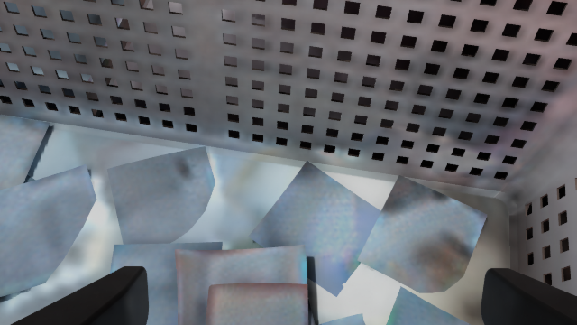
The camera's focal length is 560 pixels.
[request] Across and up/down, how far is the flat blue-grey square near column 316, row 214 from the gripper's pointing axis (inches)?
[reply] 0.5 in right, 1.8 in down
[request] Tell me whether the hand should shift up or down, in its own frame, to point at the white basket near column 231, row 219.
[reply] down
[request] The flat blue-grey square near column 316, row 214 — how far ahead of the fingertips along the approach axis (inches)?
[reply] 6.1 in
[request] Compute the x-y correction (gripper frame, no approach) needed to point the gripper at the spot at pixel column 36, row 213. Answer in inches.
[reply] 4.8 in left, 1.7 in down
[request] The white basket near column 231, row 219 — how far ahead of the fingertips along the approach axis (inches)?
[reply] 6.2 in
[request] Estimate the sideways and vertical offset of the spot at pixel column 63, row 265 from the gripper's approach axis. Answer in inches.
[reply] 4.2 in left, 2.5 in down
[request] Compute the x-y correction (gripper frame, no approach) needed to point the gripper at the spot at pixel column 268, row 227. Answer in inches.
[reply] 0.4 in left, 2.0 in down
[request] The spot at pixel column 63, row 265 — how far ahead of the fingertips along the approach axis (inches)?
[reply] 5.6 in
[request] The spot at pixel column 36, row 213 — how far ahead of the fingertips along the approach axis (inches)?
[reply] 6.2 in
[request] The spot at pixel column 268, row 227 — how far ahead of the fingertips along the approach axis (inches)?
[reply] 6.0 in
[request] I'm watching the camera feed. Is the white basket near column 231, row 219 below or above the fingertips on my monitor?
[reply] above
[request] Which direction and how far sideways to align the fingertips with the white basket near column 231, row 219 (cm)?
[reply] 2.9 cm left
